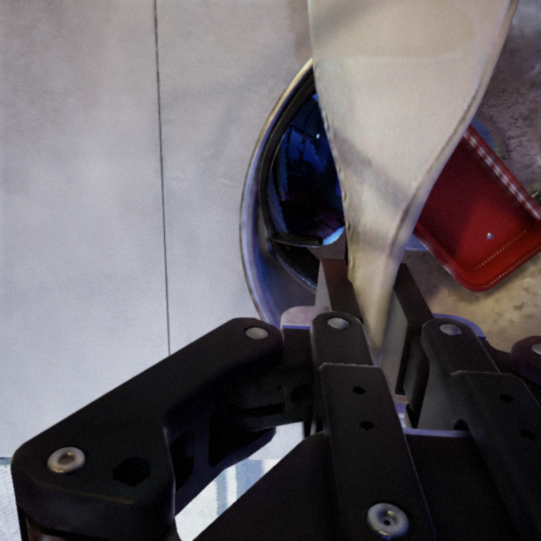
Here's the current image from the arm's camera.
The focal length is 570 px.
(1) Distance of the spot at (49,108) from the lens?
Solution: about 28.8 cm
(2) How far is the spot at (454,129) from me, looking through this camera?
Solution: about 13.5 cm
(3) How far does the spot at (129,214) lie from the point of view of this shot?
Solution: about 31.3 cm
(4) Checking: how far is the spot at (377,187) from my camera right now?
Solution: about 14.0 cm
(5) Please report the distance between the lens and the spot at (373,22).
Solution: about 12.9 cm
(6) How far is the spot at (53,48) from where the picture was taken?
Solution: about 27.6 cm
(7) Depth of the spot at (48,158) from the viewer?
Solution: about 29.8 cm
(8) So how far is the spot at (377,187) from the spot at (48,158)?
Solution: about 21.6 cm
